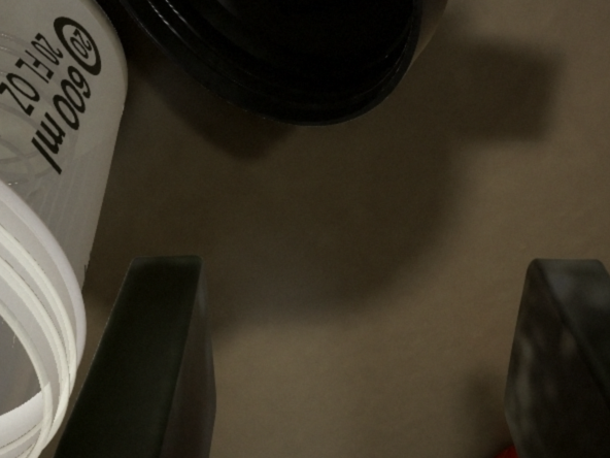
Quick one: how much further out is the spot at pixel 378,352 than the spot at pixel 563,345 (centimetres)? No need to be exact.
25
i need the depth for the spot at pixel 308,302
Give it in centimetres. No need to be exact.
29
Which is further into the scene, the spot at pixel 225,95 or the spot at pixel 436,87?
spot at pixel 436,87
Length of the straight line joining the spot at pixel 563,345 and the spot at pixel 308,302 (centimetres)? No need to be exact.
23
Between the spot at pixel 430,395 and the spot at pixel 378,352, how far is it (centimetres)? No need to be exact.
4
